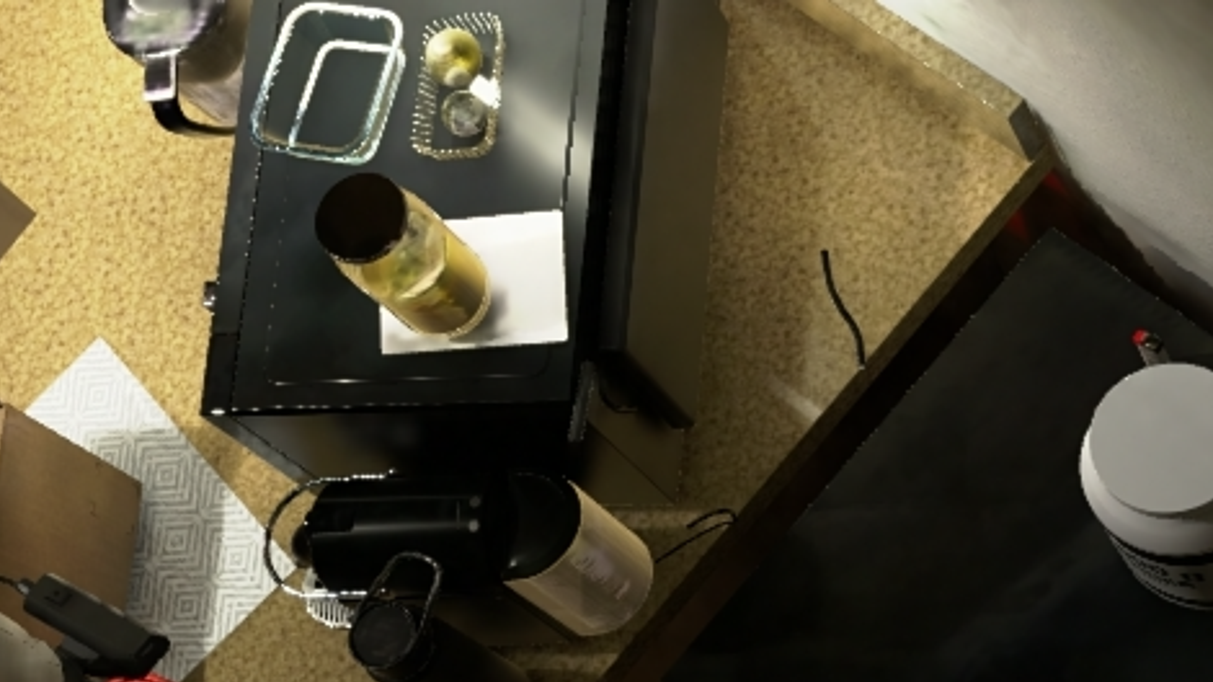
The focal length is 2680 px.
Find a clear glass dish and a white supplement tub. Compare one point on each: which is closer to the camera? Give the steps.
Clear glass dish: pixel (341, 63), depth ≈ 233.2 cm
White supplement tub: pixel (1180, 437), depth ≈ 204.2 cm
Depths: 204.2 < 233.2
Answer: white supplement tub
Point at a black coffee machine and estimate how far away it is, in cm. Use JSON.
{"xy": [419, 520], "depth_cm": 226.6}
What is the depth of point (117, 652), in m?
2.158
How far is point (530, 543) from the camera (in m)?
2.251
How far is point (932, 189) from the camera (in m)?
2.416
